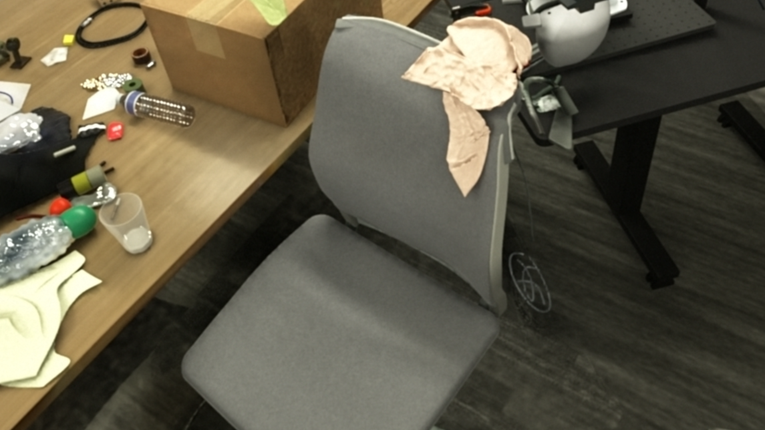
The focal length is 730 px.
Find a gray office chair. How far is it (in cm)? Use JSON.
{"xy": [323, 356], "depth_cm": 145.1}
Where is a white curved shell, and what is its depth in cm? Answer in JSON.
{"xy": [558, 49], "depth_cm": 144.5}
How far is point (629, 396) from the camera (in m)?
1.881
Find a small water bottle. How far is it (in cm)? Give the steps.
Position in the image: (143, 107)
Opposite edges: (120, 99), (195, 118)
Size in pixels = √((195 − 120)² + (118 − 99)²) = 77 px
True size ≈ 19.5 cm
Distance from the camera = focal length × true size / size in pixels = 730 × 19.5 / 77 = 184.9 cm
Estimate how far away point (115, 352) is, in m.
2.145
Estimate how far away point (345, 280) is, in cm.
158.3
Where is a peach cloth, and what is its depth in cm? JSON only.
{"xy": [476, 65], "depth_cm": 122.3}
